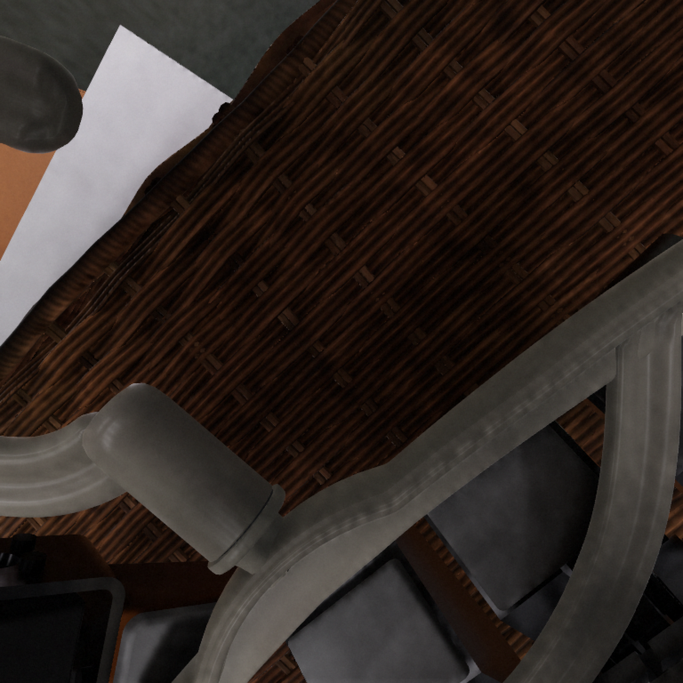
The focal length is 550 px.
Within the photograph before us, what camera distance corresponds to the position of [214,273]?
15.6cm

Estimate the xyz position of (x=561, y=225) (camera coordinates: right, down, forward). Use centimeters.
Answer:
(5.9, -3.1, 14.7)

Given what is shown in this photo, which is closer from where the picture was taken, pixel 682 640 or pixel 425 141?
pixel 682 640

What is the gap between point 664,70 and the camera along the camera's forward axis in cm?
13.8

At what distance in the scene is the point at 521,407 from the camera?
69mm

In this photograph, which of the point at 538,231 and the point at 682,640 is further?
the point at 538,231

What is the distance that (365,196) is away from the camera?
0.152 m

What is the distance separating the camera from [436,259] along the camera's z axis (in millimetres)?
152

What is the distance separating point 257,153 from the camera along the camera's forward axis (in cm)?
15.0

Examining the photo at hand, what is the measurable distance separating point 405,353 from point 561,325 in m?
0.085

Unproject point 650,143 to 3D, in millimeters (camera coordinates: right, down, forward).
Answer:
(79, -50, 140)

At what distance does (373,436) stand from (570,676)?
86 mm

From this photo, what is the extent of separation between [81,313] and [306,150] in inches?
3.15

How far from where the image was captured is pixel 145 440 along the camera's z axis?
0.229ft

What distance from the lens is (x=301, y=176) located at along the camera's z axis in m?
0.152

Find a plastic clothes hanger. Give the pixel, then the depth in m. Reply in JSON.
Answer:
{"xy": [135, 425], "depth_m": 0.070}

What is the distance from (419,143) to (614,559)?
0.111 metres

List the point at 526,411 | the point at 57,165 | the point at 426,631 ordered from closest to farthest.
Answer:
the point at 526,411 < the point at 426,631 < the point at 57,165
